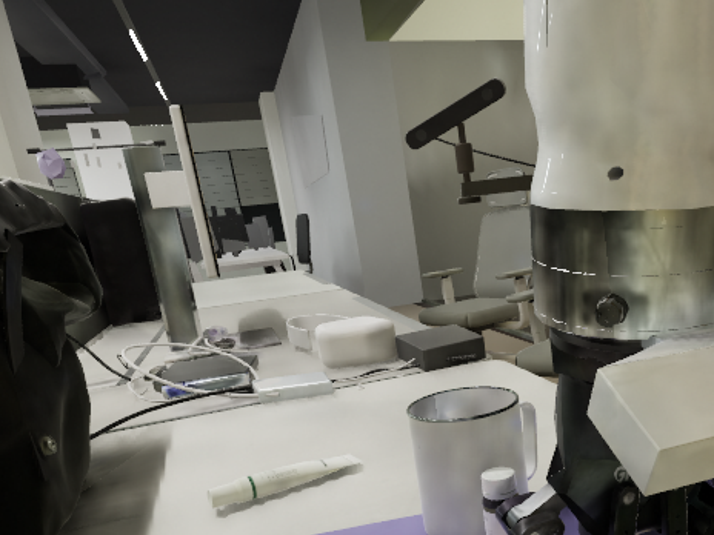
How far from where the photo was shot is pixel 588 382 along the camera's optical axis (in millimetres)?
248

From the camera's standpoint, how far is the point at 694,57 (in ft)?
0.666

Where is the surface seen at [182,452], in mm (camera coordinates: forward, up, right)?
(820, -224, -198)

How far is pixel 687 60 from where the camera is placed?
20.3 cm

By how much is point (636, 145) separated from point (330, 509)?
1.484 ft

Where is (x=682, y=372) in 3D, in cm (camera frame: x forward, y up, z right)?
(18.4, -3.1, 9.9)

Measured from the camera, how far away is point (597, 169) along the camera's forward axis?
0.223 m

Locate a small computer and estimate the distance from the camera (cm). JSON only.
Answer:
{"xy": [436, 343], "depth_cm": 106.3}

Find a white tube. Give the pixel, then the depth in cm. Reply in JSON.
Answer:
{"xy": [268, 481], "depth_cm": 62.3}

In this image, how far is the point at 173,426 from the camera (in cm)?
95.0

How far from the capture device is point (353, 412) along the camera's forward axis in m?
0.872

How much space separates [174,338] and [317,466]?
985mm

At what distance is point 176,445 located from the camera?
85.7cm

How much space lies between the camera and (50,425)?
60.9cm
